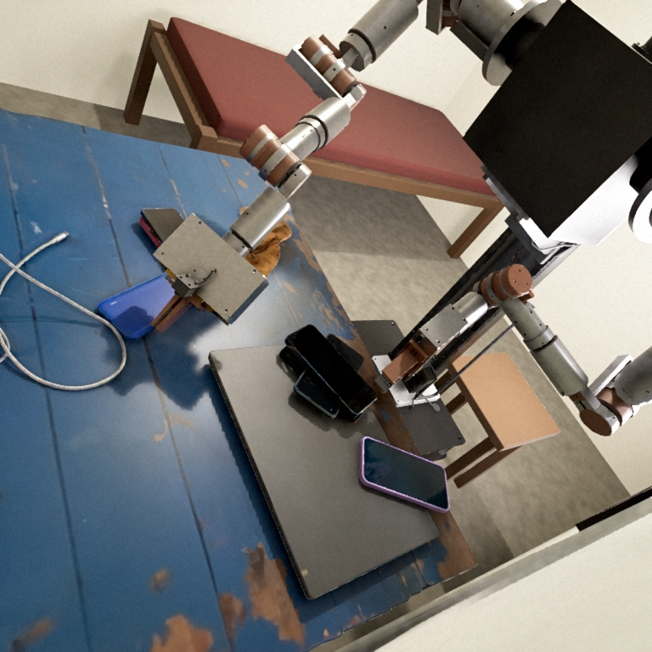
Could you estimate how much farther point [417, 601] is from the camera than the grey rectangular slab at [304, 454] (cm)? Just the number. 83.9
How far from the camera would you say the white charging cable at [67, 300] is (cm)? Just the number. 71.6
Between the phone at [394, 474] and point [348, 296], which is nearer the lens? phone at [394, 474]
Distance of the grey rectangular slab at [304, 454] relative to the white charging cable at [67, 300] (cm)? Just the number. 38.9
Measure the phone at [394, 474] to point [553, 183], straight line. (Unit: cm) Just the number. 55.7
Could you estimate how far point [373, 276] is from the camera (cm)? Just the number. 262.9
